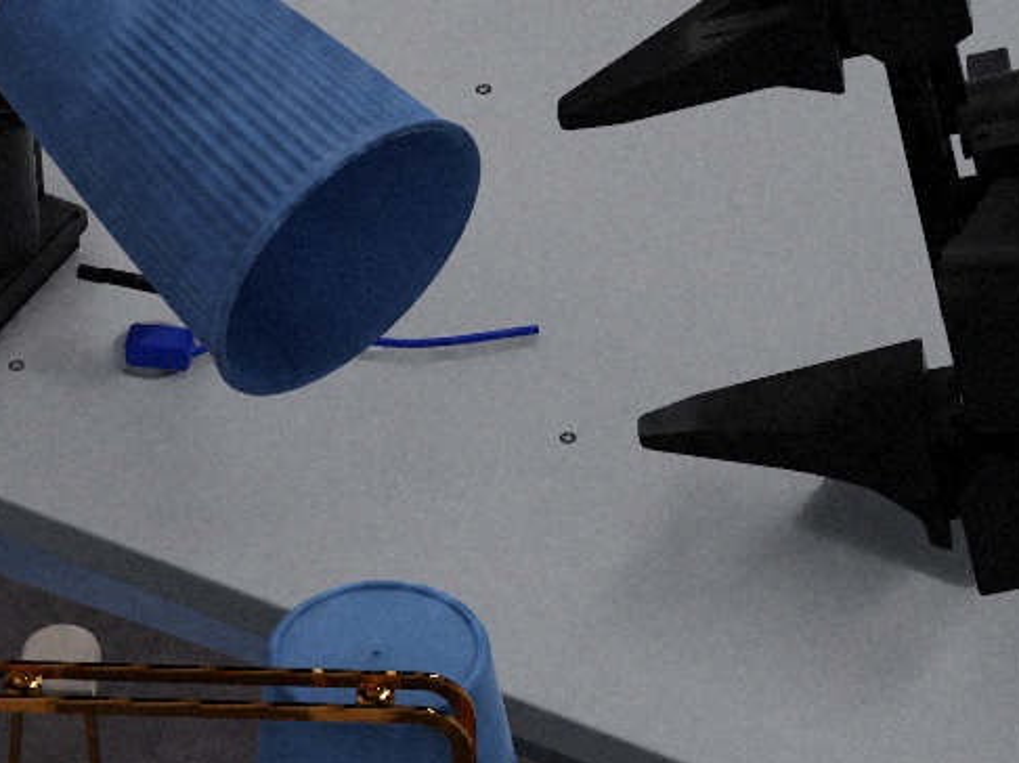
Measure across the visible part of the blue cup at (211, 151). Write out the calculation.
Actual size ≈ 7.2 cm
Endpoints: (109, 232), (345, 47)
Apparent size = √((345 - 109)² + (232 - 47)²) = 300 px
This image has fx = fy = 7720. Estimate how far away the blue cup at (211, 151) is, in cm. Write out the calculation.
Distance = focal length × actual size / apparent size = 7720 × 7.2 / 300 = 185.3 cm
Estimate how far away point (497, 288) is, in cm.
234.5
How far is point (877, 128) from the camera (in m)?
2.39
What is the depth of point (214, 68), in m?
1.84
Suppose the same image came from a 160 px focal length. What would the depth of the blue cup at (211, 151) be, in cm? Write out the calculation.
Distance = focal length × actual size / apparent size = 160 × 7.2 / 300 = 3.8 cm
